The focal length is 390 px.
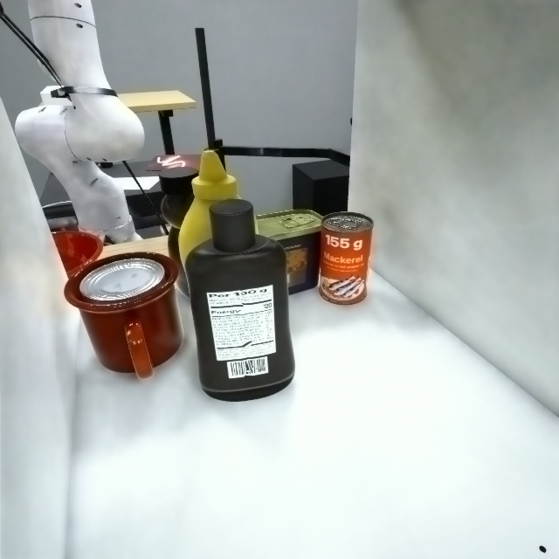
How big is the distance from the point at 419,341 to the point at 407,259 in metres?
0.092

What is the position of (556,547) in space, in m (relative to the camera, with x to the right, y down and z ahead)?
(0.153, 0.148, 0.215)

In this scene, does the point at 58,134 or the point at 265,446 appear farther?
the point at 58,134

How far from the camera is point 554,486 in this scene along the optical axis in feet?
0.801

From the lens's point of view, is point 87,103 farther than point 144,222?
No

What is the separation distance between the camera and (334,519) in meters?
0.232

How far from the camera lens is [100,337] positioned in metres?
0.318

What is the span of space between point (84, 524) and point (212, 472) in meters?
0.079

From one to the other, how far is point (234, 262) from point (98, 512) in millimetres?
175

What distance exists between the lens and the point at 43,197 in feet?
4.031

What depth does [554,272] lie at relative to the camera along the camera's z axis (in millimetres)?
265

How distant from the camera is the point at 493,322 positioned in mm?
324

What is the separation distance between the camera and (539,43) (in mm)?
240

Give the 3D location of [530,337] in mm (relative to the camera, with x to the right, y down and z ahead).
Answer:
(189, 44, 294)

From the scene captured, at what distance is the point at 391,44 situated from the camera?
35.9 cm

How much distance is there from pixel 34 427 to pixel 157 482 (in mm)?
84
